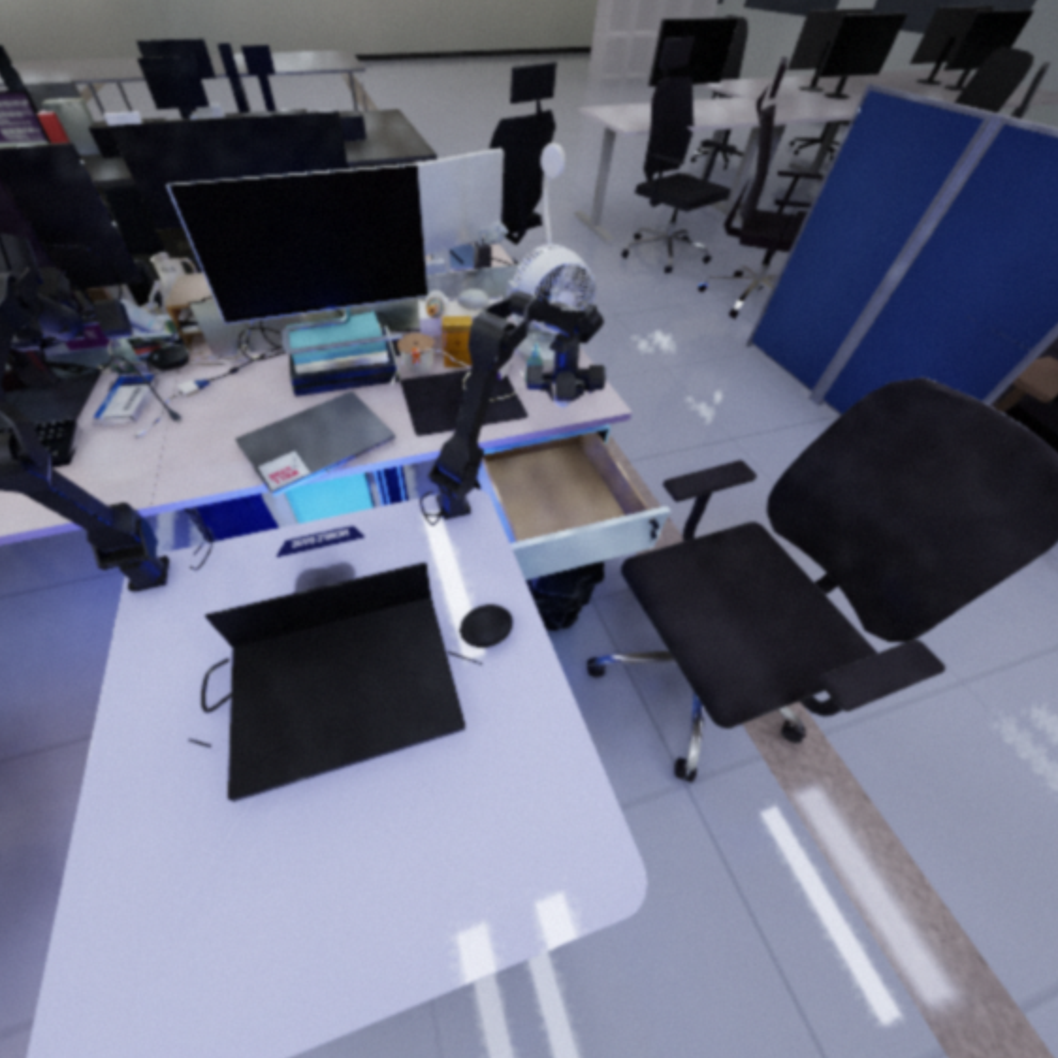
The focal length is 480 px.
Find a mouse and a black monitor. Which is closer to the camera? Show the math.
Mouse: pixel (496, 625), depth: about 84.6 cm
Black monitor: pixel (251, 270), depth: about 114.9 cm
Comparison: 84.6 < 114.9
Closer: mouse
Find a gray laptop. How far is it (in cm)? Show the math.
Position in the image: (358, 432)
Edges: (254, 467), (372, 412)
Apparent size = sqrt((372 - 254)^2 + (467 - 412)^2) = 130 px
True size: about 31.5 cm
Depth = focal length * true size / apparent size = 480 * 31.5 / 130 = 116.3 cm
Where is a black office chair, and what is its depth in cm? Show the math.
Position in the image: (912, 497)
Edges: (784, 472), (892, 694)
Apparent size = sqrt((892 - 784)^2 + (694 - 472)^2) = 247 px
True size: about 57.1 cm
Depth = focal length * true size / apparent size = 480 * 57.1 / 247 = 111.0 cm
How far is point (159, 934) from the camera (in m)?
0.607
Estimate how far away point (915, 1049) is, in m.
1.060
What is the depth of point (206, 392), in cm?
132.6
